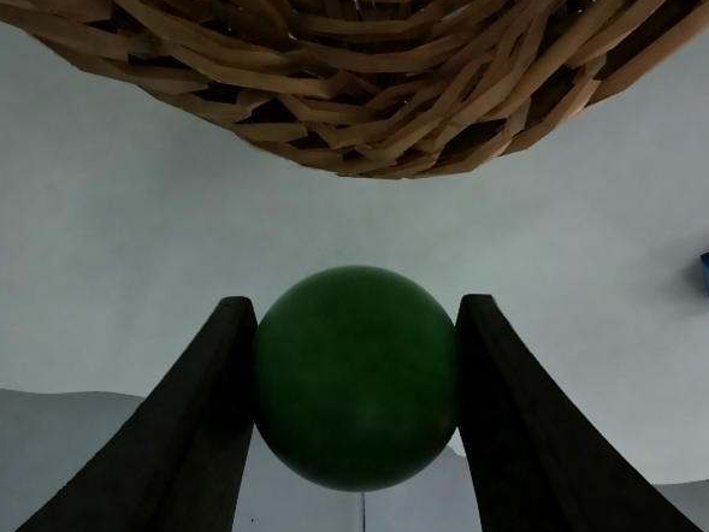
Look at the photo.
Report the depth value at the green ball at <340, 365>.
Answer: 6.4 cm
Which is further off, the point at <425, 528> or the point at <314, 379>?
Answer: The point at <425, 528>
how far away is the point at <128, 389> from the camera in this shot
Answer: 30.4 cm
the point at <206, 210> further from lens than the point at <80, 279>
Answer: No
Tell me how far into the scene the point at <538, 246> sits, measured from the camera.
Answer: 17.9 cm
